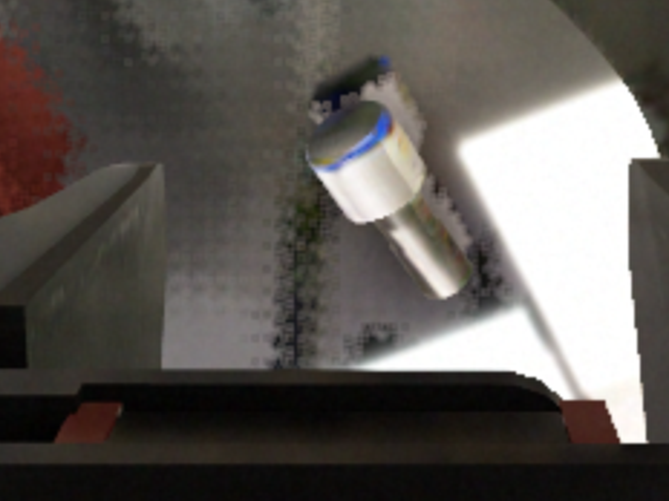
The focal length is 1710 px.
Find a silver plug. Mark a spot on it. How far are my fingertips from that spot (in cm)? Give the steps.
Where the fingertips would meet: at (404, 278), depth ≈ 18.3 cm
Silver plug: at (367, 174), depth ≈ 27.4 cm
Ahead = object depth − fingertip depth = 27.4 − 18.3 = 9.1 cm
Right of the fingertips ≈ -0.5 cm
Down from the fingertips ≈ -0.7 cm
Distance = √(ahead² + right² + down²) = √(9.1² + (-0.5)² + (-0.7)²) = 9.1 cm
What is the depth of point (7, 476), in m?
0.086
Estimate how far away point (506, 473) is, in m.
0.086
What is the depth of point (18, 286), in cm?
12.4
